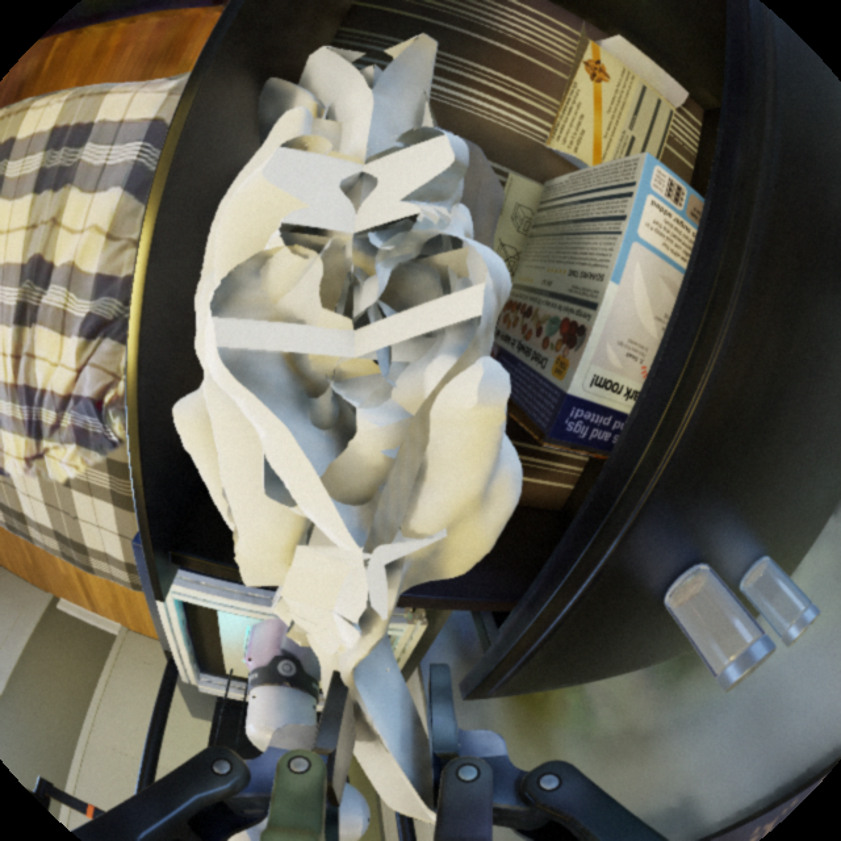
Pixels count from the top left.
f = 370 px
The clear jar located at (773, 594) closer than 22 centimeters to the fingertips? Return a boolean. False
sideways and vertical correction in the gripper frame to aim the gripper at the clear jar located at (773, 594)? Right: 32.4 centimeters and down: 8.3 centimeters
